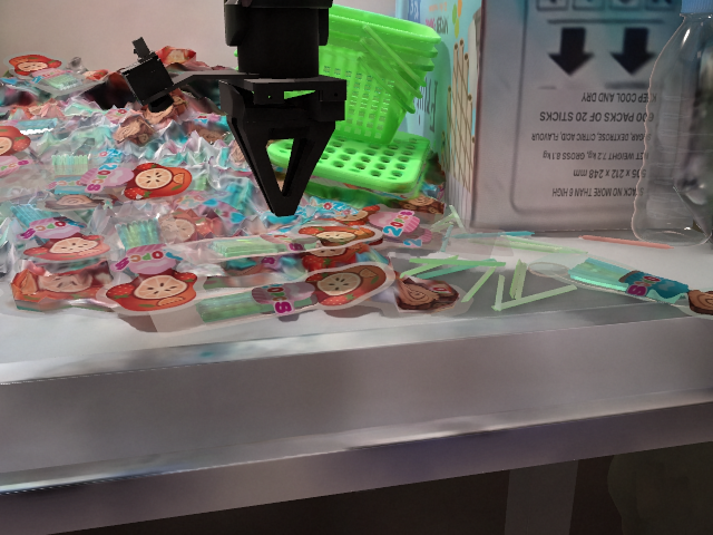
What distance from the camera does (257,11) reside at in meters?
0.455

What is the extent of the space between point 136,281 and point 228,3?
0.195 metres

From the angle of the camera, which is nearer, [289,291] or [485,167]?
[289,291]

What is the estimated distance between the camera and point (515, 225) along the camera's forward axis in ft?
2.097

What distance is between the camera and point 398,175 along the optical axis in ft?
2.212

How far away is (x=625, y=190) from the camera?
0.639 m

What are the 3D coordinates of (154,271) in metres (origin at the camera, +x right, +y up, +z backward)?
(-0.140, -0.003, -0.483)

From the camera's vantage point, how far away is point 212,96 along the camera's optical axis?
851 millimetres

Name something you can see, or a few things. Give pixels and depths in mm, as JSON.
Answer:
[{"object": "green plastic container", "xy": [351, 169], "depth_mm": 649}, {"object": "candy packets", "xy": [101, 181], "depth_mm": 601}, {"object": "empty green basket", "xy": [373, 27], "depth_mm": 681}, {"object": "clear candy packet", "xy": [198, 253], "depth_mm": 490}, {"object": "loose cartoon packet", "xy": [699, 305], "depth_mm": 466}]

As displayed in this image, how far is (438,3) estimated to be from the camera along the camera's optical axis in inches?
29.64

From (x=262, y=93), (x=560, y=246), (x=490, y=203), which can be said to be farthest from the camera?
(x=490, y=203)

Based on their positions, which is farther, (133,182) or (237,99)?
(133,182)

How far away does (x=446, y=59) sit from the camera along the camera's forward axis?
0.719m

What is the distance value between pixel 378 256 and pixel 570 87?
23.2 centimetres

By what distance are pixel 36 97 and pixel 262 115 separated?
46.3cm

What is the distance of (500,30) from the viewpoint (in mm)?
585

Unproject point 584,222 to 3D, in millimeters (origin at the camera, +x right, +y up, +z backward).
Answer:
(211, 42, -644)

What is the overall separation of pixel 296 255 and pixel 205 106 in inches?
12.58
